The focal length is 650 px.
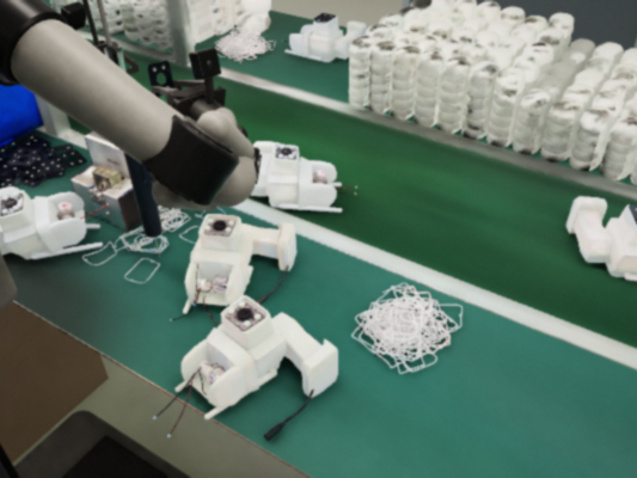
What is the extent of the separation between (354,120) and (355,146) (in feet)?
0.40

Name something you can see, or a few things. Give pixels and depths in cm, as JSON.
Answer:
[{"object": "white gaskets", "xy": [394, 325], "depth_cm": 101.9}]

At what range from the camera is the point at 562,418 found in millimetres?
900

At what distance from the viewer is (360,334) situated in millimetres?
1012

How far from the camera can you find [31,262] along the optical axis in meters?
1.18

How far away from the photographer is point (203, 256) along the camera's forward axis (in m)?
1.07

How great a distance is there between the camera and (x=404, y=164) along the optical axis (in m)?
1.41

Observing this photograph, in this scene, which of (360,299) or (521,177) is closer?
(360,299)

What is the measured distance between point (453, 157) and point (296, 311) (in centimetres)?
57.1

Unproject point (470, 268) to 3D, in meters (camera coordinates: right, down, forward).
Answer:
(0.268, 0.052, 1.145)

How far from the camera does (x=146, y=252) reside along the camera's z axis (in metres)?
1.19

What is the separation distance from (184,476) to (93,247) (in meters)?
0.59

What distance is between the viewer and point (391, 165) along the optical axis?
140.5 centimetres

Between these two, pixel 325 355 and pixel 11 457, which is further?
pixel 11 457

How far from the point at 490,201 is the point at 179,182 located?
2.636ft

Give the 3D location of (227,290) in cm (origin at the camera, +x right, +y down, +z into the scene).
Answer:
(-14.4, 8.3, 103.2)

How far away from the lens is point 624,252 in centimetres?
106.6

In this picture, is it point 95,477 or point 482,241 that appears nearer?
point 482,241
